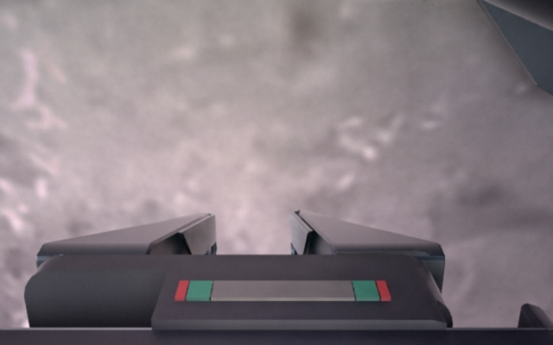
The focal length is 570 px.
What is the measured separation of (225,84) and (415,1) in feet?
0.214

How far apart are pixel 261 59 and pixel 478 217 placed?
9.8cm

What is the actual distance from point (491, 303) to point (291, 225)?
10.9 centimetres

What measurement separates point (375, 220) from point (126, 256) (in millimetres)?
127

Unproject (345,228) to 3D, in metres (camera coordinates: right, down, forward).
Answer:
(0.015, 0.013, 0.126)

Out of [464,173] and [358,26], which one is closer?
[358,26]

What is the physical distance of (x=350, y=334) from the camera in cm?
8.2

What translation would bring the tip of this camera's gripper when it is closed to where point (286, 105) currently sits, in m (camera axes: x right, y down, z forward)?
(0.010, -0.043, 0.009)

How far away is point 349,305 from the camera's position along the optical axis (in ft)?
0.283

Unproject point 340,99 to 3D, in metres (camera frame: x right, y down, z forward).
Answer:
(0.021, -0.024, 0.190)

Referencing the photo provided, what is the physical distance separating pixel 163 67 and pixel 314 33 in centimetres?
5.1

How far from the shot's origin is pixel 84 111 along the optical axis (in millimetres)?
196

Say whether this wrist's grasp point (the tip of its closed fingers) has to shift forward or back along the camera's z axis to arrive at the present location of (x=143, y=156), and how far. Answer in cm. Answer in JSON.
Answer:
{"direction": "forward", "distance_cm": 2.1}

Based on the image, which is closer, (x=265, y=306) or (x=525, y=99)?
(x=265, y=306)

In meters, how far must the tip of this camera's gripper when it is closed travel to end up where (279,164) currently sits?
0.031

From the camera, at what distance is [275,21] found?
17.9 cm

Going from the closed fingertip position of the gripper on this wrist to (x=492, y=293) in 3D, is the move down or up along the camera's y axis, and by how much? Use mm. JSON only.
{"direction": "down", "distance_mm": 27}

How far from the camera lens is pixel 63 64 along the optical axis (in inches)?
7.44

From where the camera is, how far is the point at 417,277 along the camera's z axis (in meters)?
0.094

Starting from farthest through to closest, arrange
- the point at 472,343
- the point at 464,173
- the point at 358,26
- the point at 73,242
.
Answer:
the point at 464,173 > the point at 358,26 > the point at 73,242 > the point at 472,343

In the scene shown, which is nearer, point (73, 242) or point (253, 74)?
point (73, 242)

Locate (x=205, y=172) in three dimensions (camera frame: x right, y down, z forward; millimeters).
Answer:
(-26, 0, 205)

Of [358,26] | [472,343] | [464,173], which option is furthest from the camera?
[464,173]

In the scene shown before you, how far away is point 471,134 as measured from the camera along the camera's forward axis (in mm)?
193

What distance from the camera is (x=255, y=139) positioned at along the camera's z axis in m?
0.198

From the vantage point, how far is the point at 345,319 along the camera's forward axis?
8.3 centimetres

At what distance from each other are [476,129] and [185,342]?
0.143 meters
